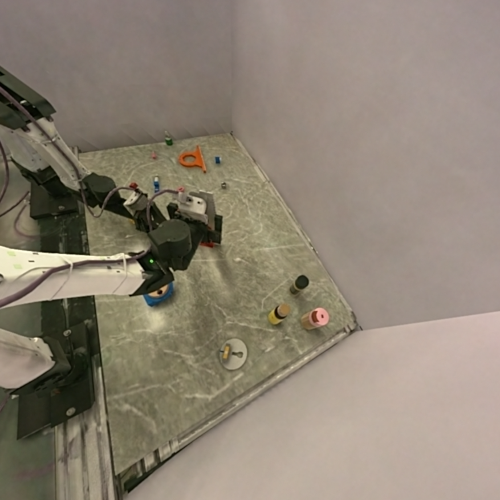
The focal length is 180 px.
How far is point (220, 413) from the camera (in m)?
0.479
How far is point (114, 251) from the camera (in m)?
0.616
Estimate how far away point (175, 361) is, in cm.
49.9
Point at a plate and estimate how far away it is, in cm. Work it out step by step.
Location: (229, 344)
Edges: (219, 354), (246, 354)
Span in pixels = 246 − 219 = 27 px
True span ≈ 7.7 cm
Depth = focal length × true span ÷ span in pixels = 180 × 7.7 ÷ 27 = 51.3 cm
